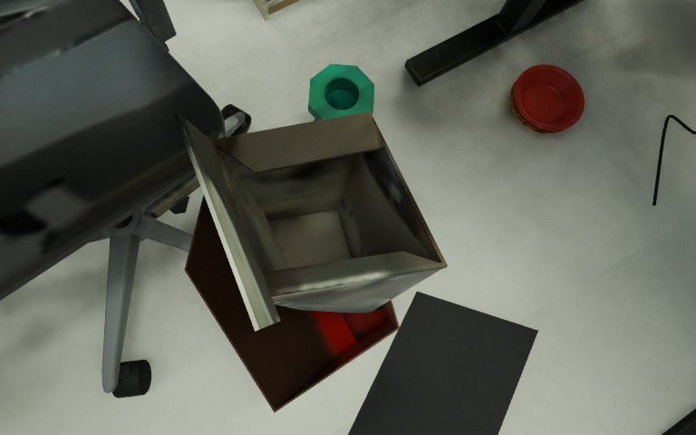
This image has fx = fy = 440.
The round red dish at pixel (543,89) measures 17.4 centimetres across.
Between the round red dish at pixel (543,89) and the open box, the lens is nearest to the open box.
